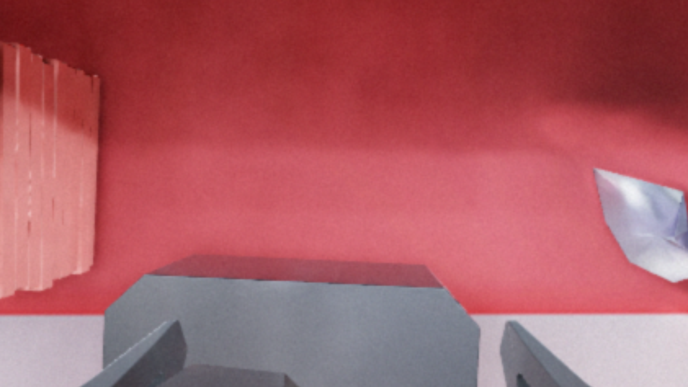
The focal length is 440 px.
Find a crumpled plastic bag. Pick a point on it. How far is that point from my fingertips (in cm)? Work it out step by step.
Where the fingertips would meet: pixel (343, 334), depth ≈ 13.6 cm
Crumpled plastic bag: pixel (639, 229), depth ≈ 91.6 cm
Forward = object depth - fingertip depth = 91.6 - 13.6 = 78.0 cm
Right of the fingertips ≈ 58.7 cm
Down from the fingertips ≈ 3.3 cm
Total distance = √(forward² + right² + down²) = √(78.0² + 58.7² + 3.3²) = 97.7 cm
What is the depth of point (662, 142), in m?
0.939
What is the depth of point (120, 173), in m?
0.933
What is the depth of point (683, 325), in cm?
94.6
